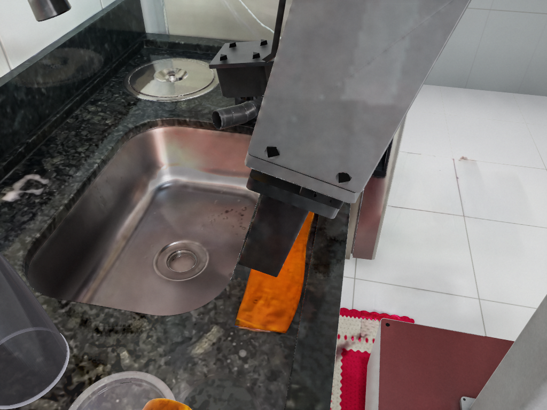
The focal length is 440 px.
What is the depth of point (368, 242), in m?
1.74
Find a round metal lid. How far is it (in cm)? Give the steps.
Location: (193, 80)
Edge pixels: (129, 78), (214, 78)
Size in pixels = 214 - 129 = 85 px
Actual size ≈ 20.3 cm
Depth = focal length × actual size / size in pixels = 440 × 20.3 / 85 = 105.1 cm
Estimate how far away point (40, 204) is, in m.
0.73
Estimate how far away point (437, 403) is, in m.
1.10
